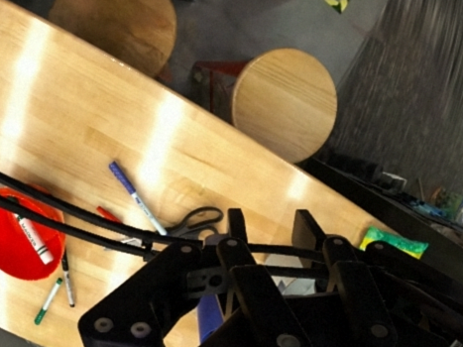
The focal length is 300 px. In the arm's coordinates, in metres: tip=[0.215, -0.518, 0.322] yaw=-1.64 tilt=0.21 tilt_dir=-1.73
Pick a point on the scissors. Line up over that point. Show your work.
Scissors: at (197, 228)
Going straight down, the gripper lands at: (193, 130)
Error right in the image: about 0.010 m
Error up in the image: about -0.155 m
Image right, in the arm's axes = (cos(yaw), sin(yaw)) = (cos(-1.64), sin(-1.64)) = (-0.069, -0.998)
Image up, in the arm's axes = (-sin(yaw), cos(yaw)) = (0.998, -0.069)
Move = error right * image right + error up * image up = 0.010 * (-0.069, -0.998) + (-0.155) * (0.998, -0.069) = (-0.155, 0.001) m
New position = tip + move = (0.215, -0.518) + (-0.155, 0.001) = (0.060, -0.517) m
Distance to move = sqrt((-0.155)^2 + 0.001^2) = 0.155 m
Lined up before the move (within 0.02 m)? 0.155 >= 0.02, so no
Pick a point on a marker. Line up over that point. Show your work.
Marker: at (47, 253)
Going straight down, the gripper lands at: (193, 130)
Error right in the image: about -0.217 m
Error up in the image: about -0.160 m
Image right, in the arm's axes = (cos(yaw), sin(yaw)) = (cos(-1.64), sin(-1.64)) = (-0.069, -0.998)
Image up, in the arm's axes = (-sin(yaw), cos(yaw)) = (0.998, -0.069)
Move = error right * image right + error up * image up = -0.217 * (-0.069, -0.998) + (-0.160) * (0.998, -0.069) = (-0.145, 0.228) m
New position = tip + move = (0.215, -0.518) + (-0.145, 0.228) = (0.070, -0.290) m
Distance to move = sqrt((-0.145)^2 + 0.228^2) = 0.270 m
Lined up before the move (within 0.02 m)? 0.270 >= 0.02, so no
